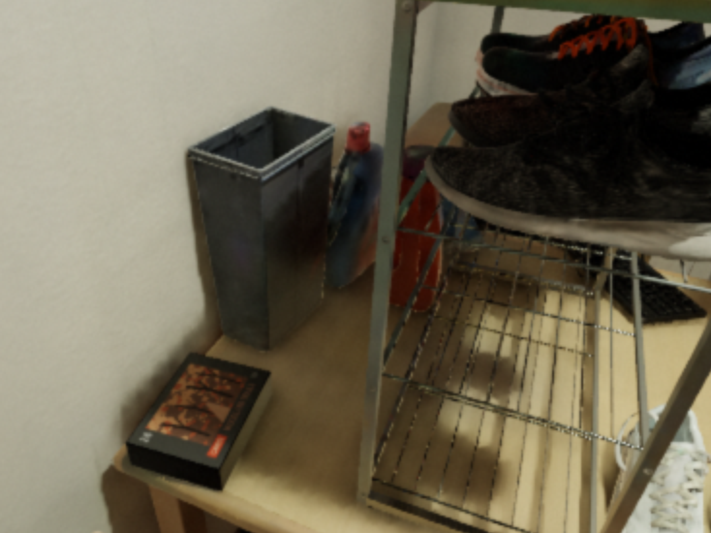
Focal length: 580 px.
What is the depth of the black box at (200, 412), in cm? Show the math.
Actual span: about 20.1 cm
Opposite edges: (169, 476), (227, 360)
Span in pixels = sqrt((227 - 169)^2 + (476 - 360)^2) = 130 px
Distance from the camera = focal length * actual span / span in pixels = 580 * 20.1 / 130 = 89.7 cm
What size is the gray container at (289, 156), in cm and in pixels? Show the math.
Actual span: about 41.2 cm
Opposite edges: (245, 344), (265, 108)
Span in pixels = sqrt((265 - 245)^2 + (344 - 108)^2) = 237 px
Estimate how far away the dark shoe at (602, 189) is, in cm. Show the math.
Actual span: about 13.0 cm
Opposite edges: (592, 243), (620, 97)
Span in pixels = sqrt((620 - 592)^2 + (243 - 97)^2) = 149 px
Distance from the camera = focal length * actual span / span in pixels = 580 * 13.0 / 149 = 50.6 cm
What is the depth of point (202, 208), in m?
0.907
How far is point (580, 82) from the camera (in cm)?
64.3
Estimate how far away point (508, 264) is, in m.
1.260
